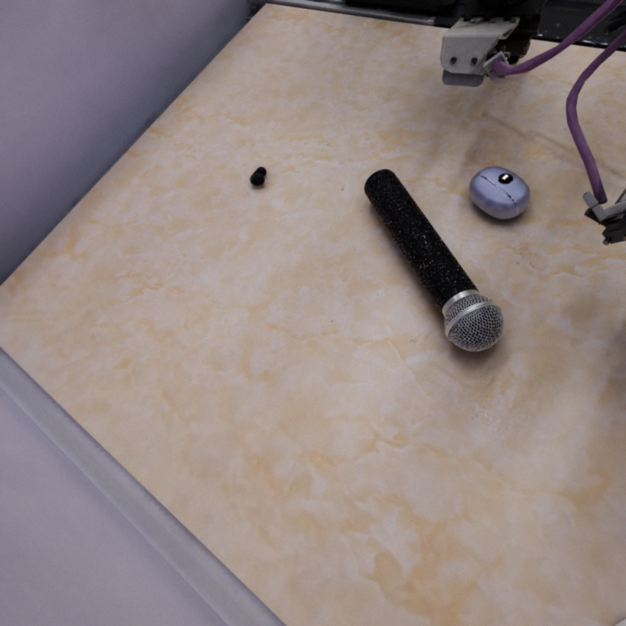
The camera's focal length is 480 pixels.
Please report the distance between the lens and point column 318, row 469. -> 17.1 inches
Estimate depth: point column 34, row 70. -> 26.0 inches
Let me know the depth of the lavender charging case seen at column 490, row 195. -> 19.2 inches
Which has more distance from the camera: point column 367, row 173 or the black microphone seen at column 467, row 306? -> Point column 367, row 173
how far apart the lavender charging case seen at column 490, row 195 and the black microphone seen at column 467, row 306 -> 5.7 inches
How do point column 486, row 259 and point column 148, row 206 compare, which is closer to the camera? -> Point column 486, row 259
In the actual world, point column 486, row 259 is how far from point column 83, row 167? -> 25.4 inches
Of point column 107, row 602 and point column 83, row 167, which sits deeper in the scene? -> Point column 83, row 167
